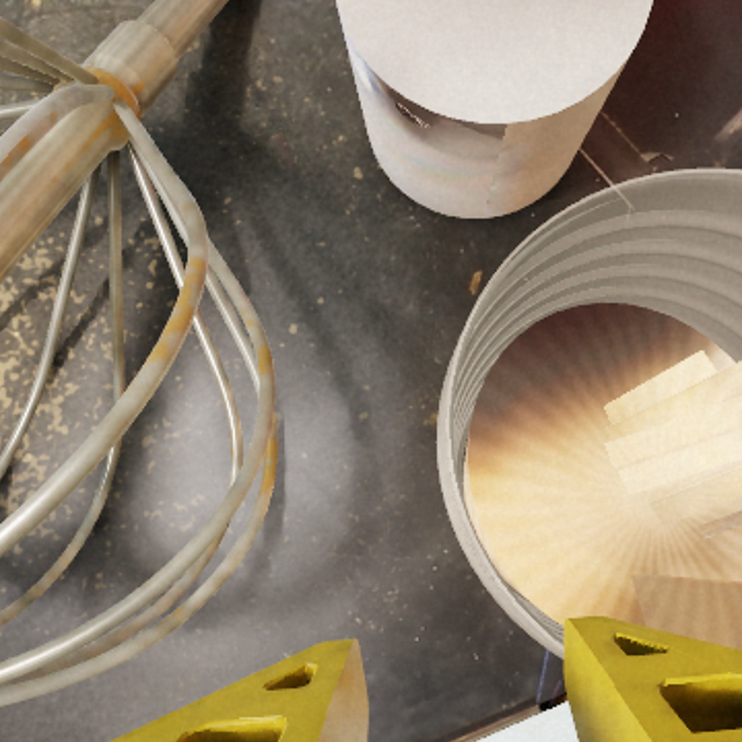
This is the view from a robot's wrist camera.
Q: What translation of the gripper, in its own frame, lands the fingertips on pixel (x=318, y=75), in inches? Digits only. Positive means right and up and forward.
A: -2, 3, 13
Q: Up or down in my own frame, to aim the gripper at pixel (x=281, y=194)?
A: up
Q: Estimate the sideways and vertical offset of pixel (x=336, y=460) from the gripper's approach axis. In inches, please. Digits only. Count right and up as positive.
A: -2, -4
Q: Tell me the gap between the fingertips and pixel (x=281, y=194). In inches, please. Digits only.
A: 13
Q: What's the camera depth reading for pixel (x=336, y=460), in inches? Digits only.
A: 14
